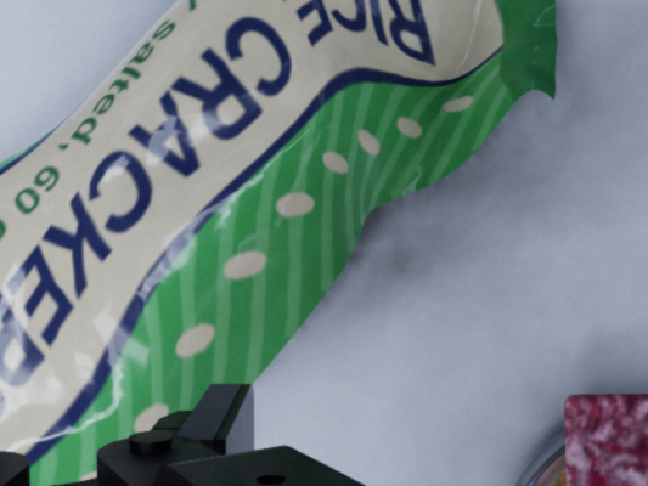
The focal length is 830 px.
pixel [429, 111] camera range = 188 mm
Euclidean pixel [429, 111]–pixel [410, 356] = 61 mm
pixel [410, 356] depth estimate = 207 mm
pixel [433, 95] camera depth = 189 mm
